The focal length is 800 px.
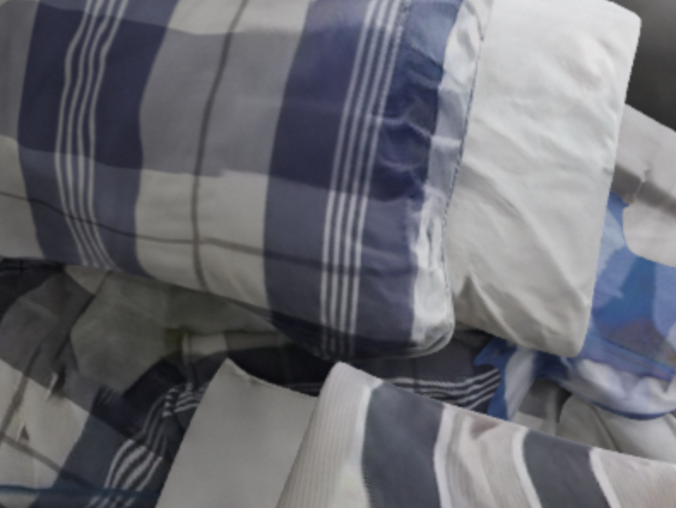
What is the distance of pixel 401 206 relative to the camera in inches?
30.80

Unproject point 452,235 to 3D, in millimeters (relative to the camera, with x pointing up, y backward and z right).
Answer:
(22, -918, 130)

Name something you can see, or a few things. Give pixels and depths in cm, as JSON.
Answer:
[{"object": "blue plaid pillow", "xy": [130, 62], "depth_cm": 80.1}]

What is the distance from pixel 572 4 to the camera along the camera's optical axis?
3.267 feet

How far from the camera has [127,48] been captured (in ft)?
2.63

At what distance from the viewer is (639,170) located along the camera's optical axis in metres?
1.16

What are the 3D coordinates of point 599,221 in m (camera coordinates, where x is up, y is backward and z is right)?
(0.038, -0.941, 0.302)

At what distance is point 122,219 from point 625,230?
70.8 cm

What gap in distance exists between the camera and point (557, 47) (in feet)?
3.15

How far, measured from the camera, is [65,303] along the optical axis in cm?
103.0

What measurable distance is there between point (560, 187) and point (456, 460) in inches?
14.02

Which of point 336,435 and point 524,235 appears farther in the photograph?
point 524,235

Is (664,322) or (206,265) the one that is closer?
(206,265)

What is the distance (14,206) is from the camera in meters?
0.93

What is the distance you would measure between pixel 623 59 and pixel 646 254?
0.30 metres

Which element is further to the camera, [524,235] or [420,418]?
[524,235]

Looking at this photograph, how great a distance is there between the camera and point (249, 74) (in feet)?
2.52

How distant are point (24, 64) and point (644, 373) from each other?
33.32 inches
